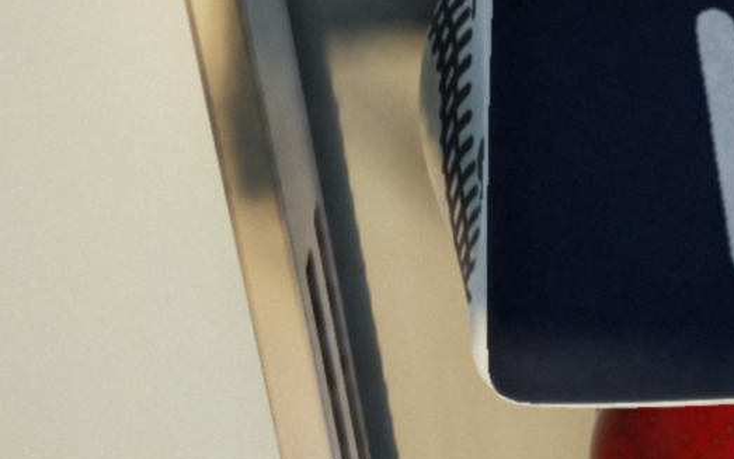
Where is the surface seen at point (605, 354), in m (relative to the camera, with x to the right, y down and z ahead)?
(0.033, 0.017, 0.212)

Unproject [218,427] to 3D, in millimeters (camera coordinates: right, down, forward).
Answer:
(-30, 40, 317)

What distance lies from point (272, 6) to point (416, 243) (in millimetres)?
60

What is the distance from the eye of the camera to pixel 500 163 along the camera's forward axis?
0.666ft

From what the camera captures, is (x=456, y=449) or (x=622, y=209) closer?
(x=622, y=209)

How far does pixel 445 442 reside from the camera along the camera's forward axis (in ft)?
1.019

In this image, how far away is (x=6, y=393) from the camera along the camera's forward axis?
31.5 centimetres

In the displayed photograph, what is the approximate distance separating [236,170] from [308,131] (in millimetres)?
46

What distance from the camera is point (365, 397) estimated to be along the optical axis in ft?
1.006

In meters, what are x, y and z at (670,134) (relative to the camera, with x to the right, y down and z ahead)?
(0.039, -0.012, 0.198)

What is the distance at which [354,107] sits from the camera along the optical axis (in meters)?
0.281

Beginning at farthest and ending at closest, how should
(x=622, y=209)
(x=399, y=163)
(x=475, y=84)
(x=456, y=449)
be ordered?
(x=456, y=449)
(x=399, y=163)
(x=475, y=84)
(x=622, y=209)

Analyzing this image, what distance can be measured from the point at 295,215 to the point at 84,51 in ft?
0.202

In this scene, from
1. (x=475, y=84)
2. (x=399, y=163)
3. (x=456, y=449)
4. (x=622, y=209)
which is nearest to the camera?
(x=622, y=209)

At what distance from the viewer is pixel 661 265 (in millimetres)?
205

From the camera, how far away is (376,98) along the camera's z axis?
0.920 ft

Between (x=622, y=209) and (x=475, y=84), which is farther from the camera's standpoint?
(x=475, y=84)

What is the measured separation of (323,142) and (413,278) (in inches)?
1.28

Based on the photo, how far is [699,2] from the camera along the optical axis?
0.191 m

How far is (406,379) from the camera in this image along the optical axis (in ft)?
1.000

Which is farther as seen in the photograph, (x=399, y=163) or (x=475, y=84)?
(x=399, y=163)

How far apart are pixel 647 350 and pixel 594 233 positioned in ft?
0.064

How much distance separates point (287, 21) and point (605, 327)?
0.300ft
